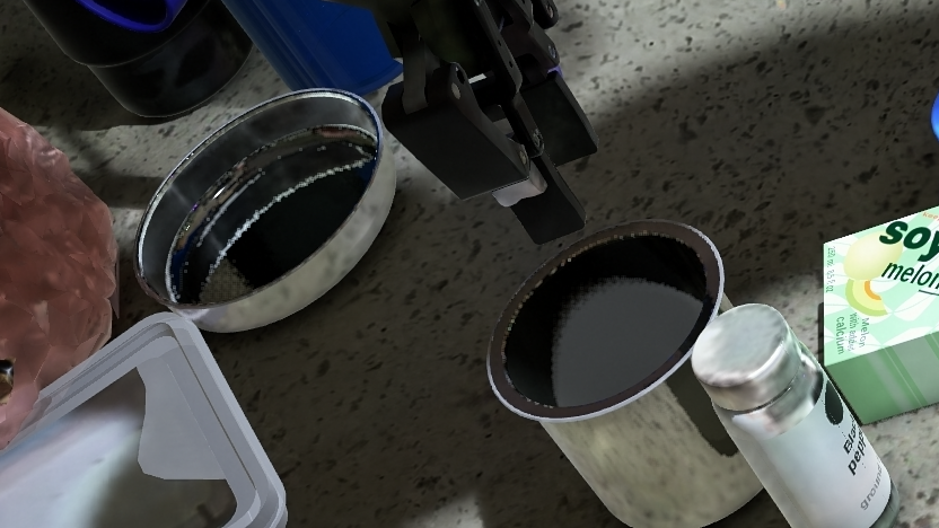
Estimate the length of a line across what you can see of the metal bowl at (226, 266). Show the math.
Physical size ≈ 13.1 cm
Edges: (157, 301), (380, 123)
Size in pixels = sqrt((380 - 157)^2 + (301 - 123)^2) = 285 px
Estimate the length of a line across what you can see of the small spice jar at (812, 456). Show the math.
Physical size ≈ 4.1 cm
Edges: (765, 488), (858, 426)
Size in pixels = sqrt((858 - 765)^2 + (488 - 426)^2) = 112 px
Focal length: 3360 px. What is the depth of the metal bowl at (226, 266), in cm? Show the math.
Distance from the camera = focal length * physical size / size in pixels = 3360 * 13.1 / 285 = 154.4 cm
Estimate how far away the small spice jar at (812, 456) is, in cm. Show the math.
Distance from the camera = focal length * physical size / size in pixels = 3360 * 4.1 / 112 = 123.0 cm
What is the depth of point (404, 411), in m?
1.42
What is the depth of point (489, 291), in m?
1.45
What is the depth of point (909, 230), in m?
1.29
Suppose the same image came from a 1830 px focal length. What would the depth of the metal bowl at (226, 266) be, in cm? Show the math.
Distance from the camera = focal length * physical size / size in pixels = 1830 * 13.1 / 285 = 84.1 cm
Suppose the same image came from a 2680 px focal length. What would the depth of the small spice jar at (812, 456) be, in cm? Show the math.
Distance from the camera = focal length * physical size / size in pixels = 2680 * 4.1 / 112 = 98.1 cm
